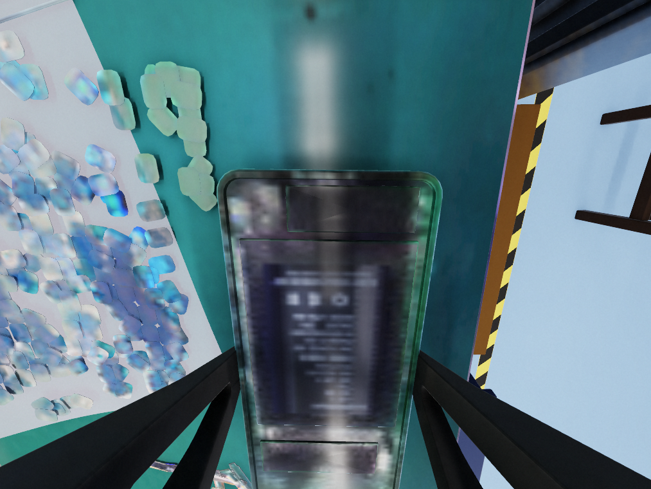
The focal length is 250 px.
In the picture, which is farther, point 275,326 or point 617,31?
point 617,31

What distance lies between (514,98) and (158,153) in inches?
5.90

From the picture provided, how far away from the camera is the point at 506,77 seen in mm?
98

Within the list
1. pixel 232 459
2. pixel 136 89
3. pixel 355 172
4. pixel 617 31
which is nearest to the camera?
pixel 355 172

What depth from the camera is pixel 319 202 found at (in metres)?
0.08

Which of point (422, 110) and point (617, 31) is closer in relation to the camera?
point (422, 110)

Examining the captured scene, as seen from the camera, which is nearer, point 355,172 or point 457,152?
point 355,172

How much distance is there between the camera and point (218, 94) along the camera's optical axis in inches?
3.96

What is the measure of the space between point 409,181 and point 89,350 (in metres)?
0.18

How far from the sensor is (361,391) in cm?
10.3

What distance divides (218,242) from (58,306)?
0.289 ft

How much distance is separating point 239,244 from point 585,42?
36.4cm

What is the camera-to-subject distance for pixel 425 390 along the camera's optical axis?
0.307ft

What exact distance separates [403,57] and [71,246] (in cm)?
16.6

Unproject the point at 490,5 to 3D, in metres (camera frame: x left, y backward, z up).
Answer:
(-0.061, -0.091, 0.088)

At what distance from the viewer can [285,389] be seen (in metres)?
0.10

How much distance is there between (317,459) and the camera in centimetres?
11.6

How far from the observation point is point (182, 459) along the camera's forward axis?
0.08m

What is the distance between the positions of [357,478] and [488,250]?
12.8 cm

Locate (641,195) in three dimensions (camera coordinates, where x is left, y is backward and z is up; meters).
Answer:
(-0.872, -0.681, 0.134)

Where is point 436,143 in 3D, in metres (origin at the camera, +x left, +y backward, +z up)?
(-0.047, -0.105, 0.043)

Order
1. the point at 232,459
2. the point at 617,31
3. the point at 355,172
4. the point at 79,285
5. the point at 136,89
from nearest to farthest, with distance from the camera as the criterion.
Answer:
the point at 355,172 → the point at 136,89 → the point at 79,285 → the point at 232,459 → the point at 617,31

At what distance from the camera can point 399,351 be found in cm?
9.6
